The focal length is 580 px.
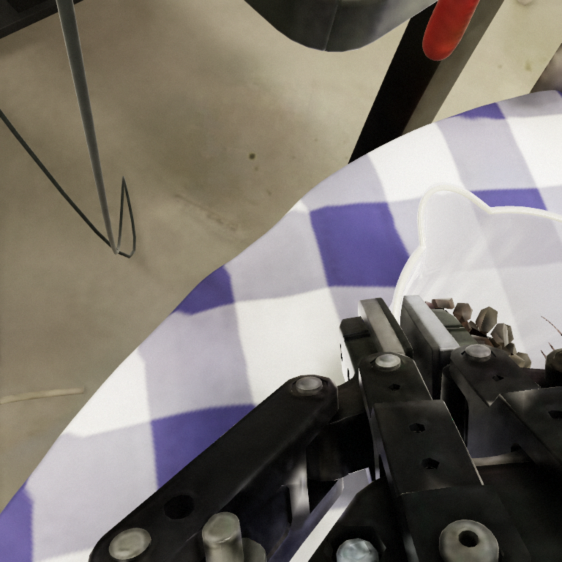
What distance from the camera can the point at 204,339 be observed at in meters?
0.236

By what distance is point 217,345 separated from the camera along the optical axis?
9.27 inches

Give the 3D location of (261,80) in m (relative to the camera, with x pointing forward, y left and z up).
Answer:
(1.280, 0.043, 0.444)

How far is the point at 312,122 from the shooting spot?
125.1 cm

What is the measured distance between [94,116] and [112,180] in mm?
158

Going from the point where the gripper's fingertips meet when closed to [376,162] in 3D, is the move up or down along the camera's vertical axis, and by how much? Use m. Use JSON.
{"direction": "up", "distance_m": 0.073}

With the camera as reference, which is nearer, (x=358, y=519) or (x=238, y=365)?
(x=358, y=519)

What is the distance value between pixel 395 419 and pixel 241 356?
0.143m

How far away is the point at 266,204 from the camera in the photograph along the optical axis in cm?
114.5

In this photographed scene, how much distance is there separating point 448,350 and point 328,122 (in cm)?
118.6

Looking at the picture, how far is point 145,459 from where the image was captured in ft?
0.701

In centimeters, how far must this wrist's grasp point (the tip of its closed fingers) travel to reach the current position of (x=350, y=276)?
9.0

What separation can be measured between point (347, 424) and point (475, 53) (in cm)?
150.7

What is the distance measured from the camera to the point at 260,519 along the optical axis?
97 millimetres

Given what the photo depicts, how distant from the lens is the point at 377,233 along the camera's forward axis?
0.269 m

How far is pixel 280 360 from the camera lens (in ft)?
0.777

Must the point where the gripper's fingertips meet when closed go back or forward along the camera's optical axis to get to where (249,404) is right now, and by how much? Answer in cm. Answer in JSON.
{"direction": "forward", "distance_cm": 5.8}

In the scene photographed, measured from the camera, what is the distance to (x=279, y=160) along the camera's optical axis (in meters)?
1.195

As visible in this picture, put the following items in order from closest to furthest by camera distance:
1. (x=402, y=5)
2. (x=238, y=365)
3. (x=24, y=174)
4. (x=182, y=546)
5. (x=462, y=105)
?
1. (x=182, y=546)
2. (x=402, y=5)
3. (x=238, y=365)
4. (x=24, y=174)
5. (x=462, y=105)

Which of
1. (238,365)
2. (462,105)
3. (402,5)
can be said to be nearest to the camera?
(402,5)

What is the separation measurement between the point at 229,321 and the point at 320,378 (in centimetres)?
12.4

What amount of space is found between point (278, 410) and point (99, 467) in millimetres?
127

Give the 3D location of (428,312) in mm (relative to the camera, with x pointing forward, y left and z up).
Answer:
(150, -38, -8)

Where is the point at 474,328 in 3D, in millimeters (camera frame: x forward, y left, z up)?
(218, -73, -18)

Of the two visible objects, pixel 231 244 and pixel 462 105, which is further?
pixel 462 105

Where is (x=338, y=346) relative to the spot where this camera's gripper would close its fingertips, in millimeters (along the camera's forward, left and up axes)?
(74, 7, -14)

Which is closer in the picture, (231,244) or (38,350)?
(38,350)
